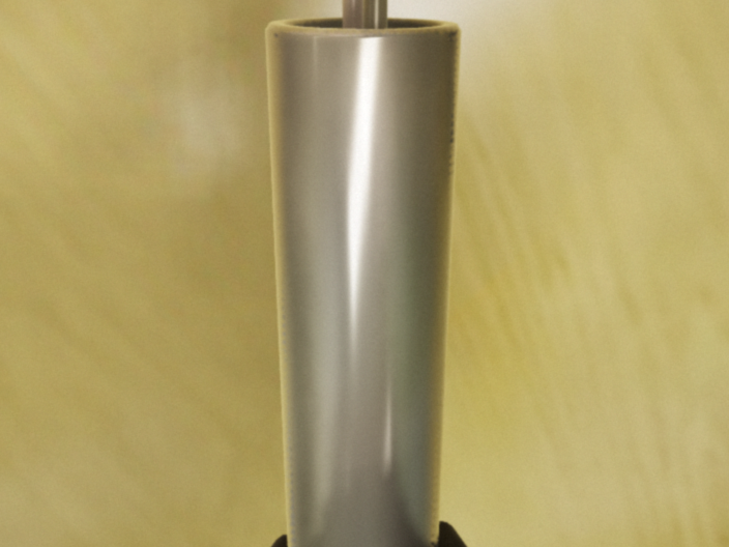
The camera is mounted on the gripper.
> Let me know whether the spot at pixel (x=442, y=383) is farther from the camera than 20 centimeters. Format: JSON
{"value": false}
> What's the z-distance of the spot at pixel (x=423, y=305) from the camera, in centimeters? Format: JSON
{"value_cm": 7.4}
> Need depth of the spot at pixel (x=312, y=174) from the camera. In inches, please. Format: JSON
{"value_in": 2.7}
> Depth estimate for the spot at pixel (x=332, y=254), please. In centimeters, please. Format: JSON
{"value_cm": 7.0}
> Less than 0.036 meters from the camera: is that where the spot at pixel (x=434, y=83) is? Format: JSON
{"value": false}
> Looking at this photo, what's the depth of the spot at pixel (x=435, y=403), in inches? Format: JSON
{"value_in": 3.2}
